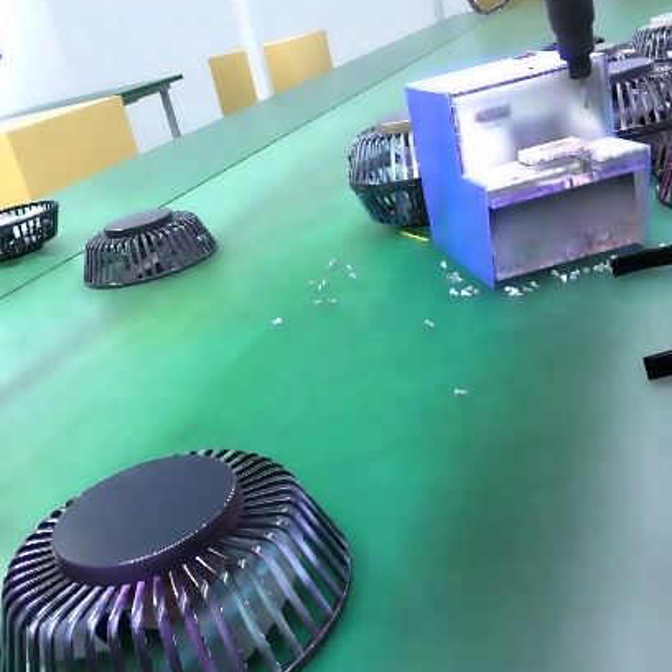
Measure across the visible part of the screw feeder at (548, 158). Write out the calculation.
Actual span ≈ 16.7 cm
Opposite edges: (425, 192), (622, 139)
Span in pixels = √((622 - 425)² + (192 - 139)²) = 204 px
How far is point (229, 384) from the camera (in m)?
0.542
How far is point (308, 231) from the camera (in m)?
0.868
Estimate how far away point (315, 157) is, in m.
1.285
